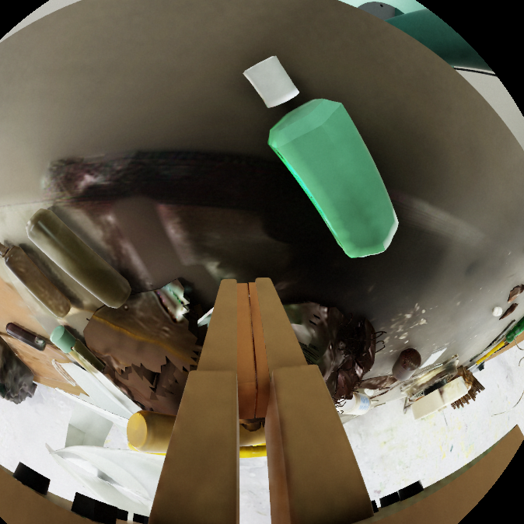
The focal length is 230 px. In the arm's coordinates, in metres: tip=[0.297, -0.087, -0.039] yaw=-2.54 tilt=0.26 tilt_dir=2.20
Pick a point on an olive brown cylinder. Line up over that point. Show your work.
Olive brown cylinder: at (106, 289)
Spot straight below the gripper: (242, 240)
Gap right in the picture ~ -0.059 m
Gap up in the picture ~ -0.012 m
Picture right, in the arm's axes = (cos(yaw), sin(yaw)) = (cos(-2.54), sin(-2.54)) = (-0.824, -0.566)
Picture up, in the arm's axes = (-sin(yaw), cos(yaw)) = (0.566, -0.824)
Move = gap right * picture right + gap up * picture up = -0.059 * (-0.824, -0.566) + (-0.012) * (0.566, -0.824) = (0.042, 0.043) m
Goal = tip + move = (0.297, -0.087) + (0.042, 0.043) = (0.339, -0.044) m
Length of the move = sqrt(0.042**2 + 0.043**2) = 0.060 m
Already lined up (within 0.02 m)? 0.060 >= 0.02, so no
